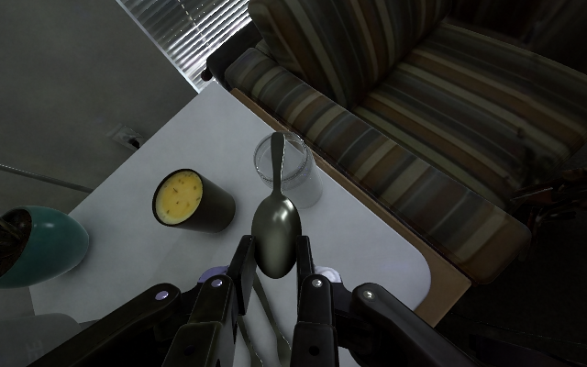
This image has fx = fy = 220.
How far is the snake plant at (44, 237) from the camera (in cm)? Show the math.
Physical span ≈ 13.5 cm
Endpoints: (44, 206), (44, 281)
Span in the image = 281 - 206 = 75 px
Depth = focal length * physical span / span in the image = 220 * 13.5 / 75 = 39.6 cm
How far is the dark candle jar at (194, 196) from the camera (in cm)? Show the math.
Physical span ≈ 8.8 cm
Endpoints: (189, 230), (199, 173)
Span in the image = sqrt((199 - 189)^2 + (230 - 173)^2) = 58 px
Depth = focal length * physical span / span in the image = 220 * 8.8 / 58 = 33.4 cm
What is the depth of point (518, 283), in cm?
79.7
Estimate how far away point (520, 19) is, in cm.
63.6
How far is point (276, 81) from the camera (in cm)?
55.2
